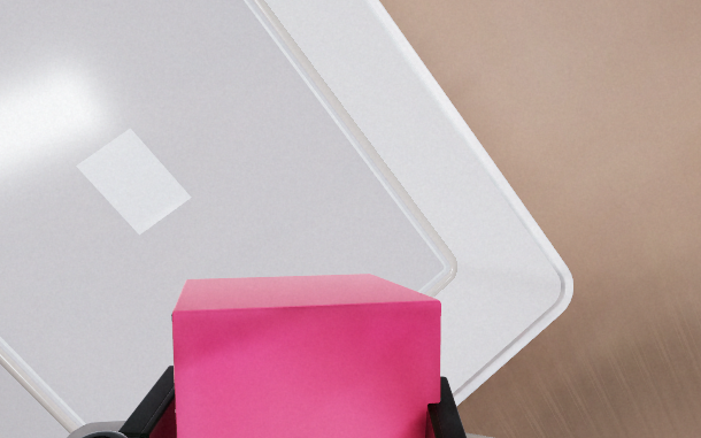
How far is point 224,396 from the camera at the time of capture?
123mm

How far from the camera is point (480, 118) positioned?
0.347 m

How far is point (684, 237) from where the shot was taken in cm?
37.9

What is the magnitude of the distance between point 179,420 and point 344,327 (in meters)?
0.041

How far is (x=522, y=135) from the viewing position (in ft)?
1.159

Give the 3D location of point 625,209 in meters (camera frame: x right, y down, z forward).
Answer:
(0.175, -0.004, 0.369)

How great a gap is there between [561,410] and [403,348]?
27.6 centimetres

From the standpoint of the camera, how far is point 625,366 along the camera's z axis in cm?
37.0

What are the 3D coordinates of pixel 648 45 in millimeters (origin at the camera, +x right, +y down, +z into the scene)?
(186, -106, 372)

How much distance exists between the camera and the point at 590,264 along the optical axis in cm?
36.4

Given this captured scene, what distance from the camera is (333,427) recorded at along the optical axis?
128mm

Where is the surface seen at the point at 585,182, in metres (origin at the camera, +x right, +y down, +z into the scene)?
(0.146, -0.021, 0.363)

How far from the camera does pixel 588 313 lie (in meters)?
0.364

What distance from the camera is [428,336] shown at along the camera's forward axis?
0.438 ft
